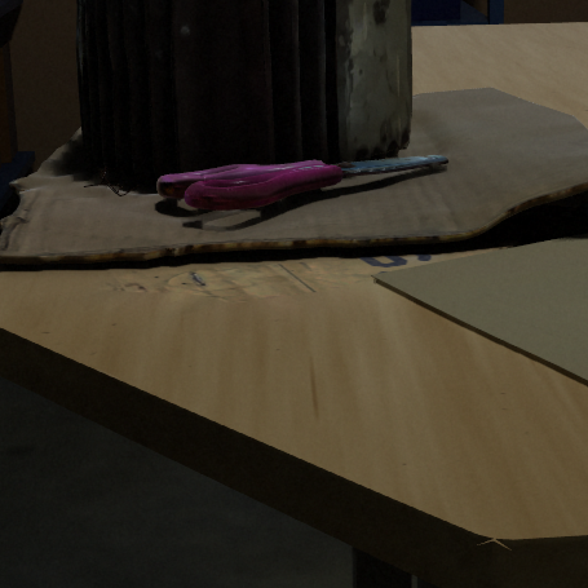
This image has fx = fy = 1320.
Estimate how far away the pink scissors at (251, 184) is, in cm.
58.8
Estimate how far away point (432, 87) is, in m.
0.878
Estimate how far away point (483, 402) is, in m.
0.372
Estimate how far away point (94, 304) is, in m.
0.459
